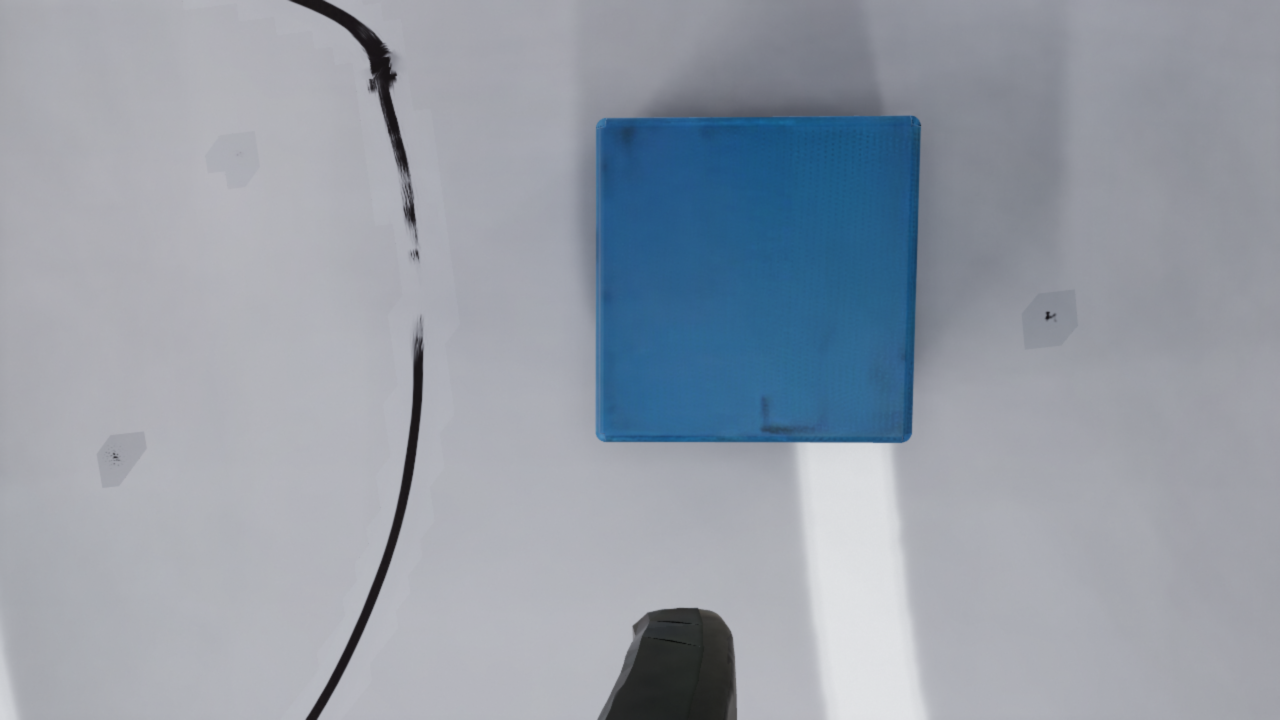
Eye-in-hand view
- required jaw opening for the blue cube @ [756, 242] (centimeters): 4.9
